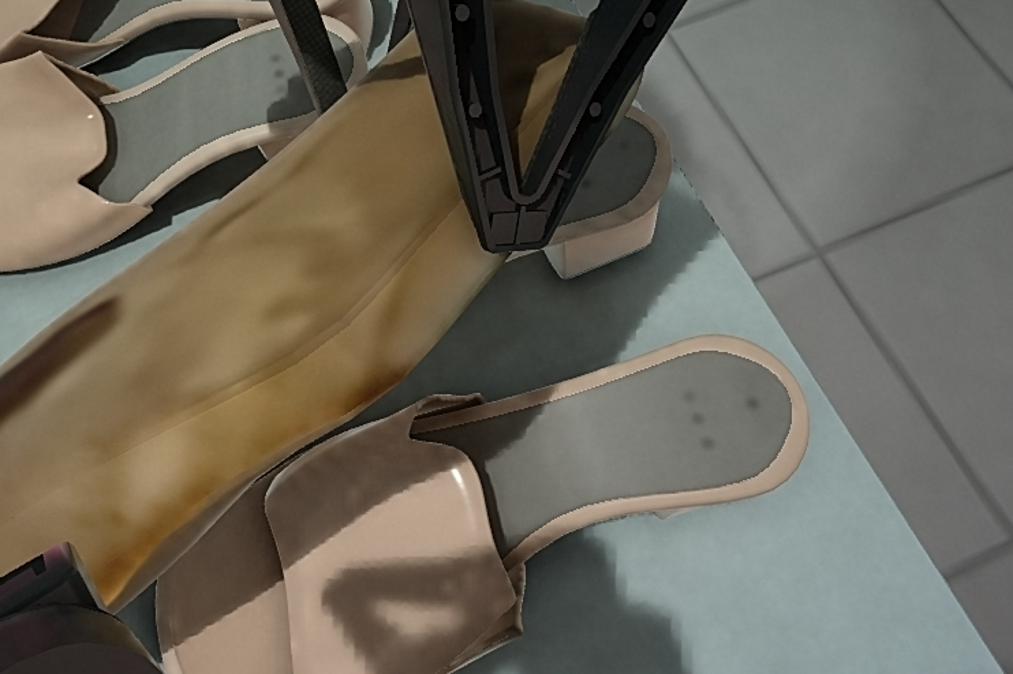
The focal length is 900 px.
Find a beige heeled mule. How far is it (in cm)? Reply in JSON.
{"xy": [355, 607], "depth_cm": 30.2}
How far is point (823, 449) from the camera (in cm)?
35.3
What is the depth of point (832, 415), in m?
0.36
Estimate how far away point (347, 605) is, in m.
0.30
